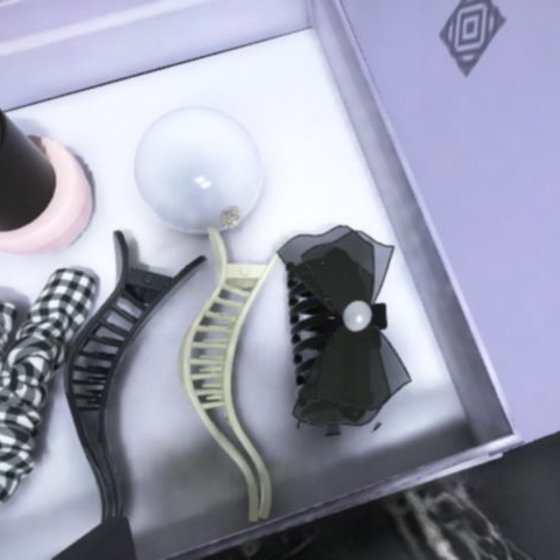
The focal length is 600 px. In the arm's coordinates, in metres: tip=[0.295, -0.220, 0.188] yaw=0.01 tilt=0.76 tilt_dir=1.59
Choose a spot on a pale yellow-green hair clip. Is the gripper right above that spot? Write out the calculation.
Pale yellow-green hair clip: at (231, 280)
Where the gripper would land: (359, 527)
Gap right in the image ~ -0.050 m
Gap up in the image ~ 0.094 m
Image right, in the arm's axes = (cos(yaw), sin(yaw)) = (cos(0.01), sin(0.01)) = (1.000, 0.010)
Image up, in the arm's axes = (-sin(yaw), cos(yaw)) = (-0.010, 1.000)
Move = gap right * image right + gap up * image up = -0.050 * (1.000, 0.010) + 0.094 * (-0.010, 1.000) = (-0.051, 0.093) m
Target = tip + move = (0.295, -0.220) + (-0.051, 0.093) = (0.244, -0.127) m
Length of the move = sqrt((-0.051)**2 + 0.093**2) = 0.106 m
Lined up (within 0.02 m)? 0.106 >= 0.02, so no
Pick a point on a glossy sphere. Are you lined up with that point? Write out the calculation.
Glossy sphere: at (224, 180)
Where the gripper would land: (359, 527)
Gap right in the image ~ -0.050 m
Gap up in the image ~ 0.125 m
Image right, in the arm's axes = (cos(yaw), sin(yaw)) = (cos(0.01), sin(0.01)) = (1.000, 0.010)
Image up, in the arm's axes = (-sin(yaw), cos(yaw)) = (-0.010, 1.000)
Move = gap right * image right + gap up * image up = -0.050 * (1.000, 0.010) + 0.125 * (-0.010, 1.000) = (-0.051, 0.124) m
Target = tip + move = (0.295, -0.220) + (-0.051, 0.124) = (0.244, -0.096) m
Length of the move = sqrt((-0.051)**2 + 0.124**2) = 0.134 m
Lined up (within 0.02 m)? 0.134 >= 0.02, so no
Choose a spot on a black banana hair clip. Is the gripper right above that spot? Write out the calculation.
Black banana hair clip: at (142, 282)
Where the gripper would land: (359, 527)
Gap right in the image ~ -0.082 m
Gap up in the image ~ 0.089 m
Image right, in the arm's axes = (cos(yaw), sin(yaw)) = (cos(0.01), sin(0.01)) = (1.000, 0.010)
Image up, in the arm's axes = (-sin(yaw), cos(yaw)) = (-0.010, 1.000)
Move = gap right * image right + gap up * image up = -0.082 * (1.000, 0.010) + 0.089 * (-0.010, 1.000) = (-0.083, 0.088) m
Target = tip + move = (0.295, -0.220) + (-0.083, 0.088) = (0.212, -0.132) m
Length of the move = sqrt((-0.083)**2 + 0.088**2) = 0.121 m
Lined up (within 0.02 m)? 0.121 >= 0.02, so no
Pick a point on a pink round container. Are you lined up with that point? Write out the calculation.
Pink round container: at (68, 224)
Where the gripper would land: (359, 527)
Gap right in the image ~ -0.118 m
Gap up in the image ~ 0.116 m
Image right, in the arm's axes = (cos(yaw), sin(yaw)) = (cos(0.01), sin(0.01)) = (1.000, 0.010)
Image up, in the arm's axes = (-sin(yaw), cos(yaw)) = (-0.010, 1.000)
Move = gap right * image right + gap up * image up = -0.118 * (1.000, 0.010) + 0.116 * (-0.010, 1.000) = (-0.119, 0.115) m
Target = tip + move = (0.295, -0.220) + (-0.119, 0.115) = (0.176, -0.105) m
Length of the move = sqrt((-0.119)**2 + 0.115**2) = 0.165 m
Lined up (within 0.02 m)? 0.165 >= 0.02, so no
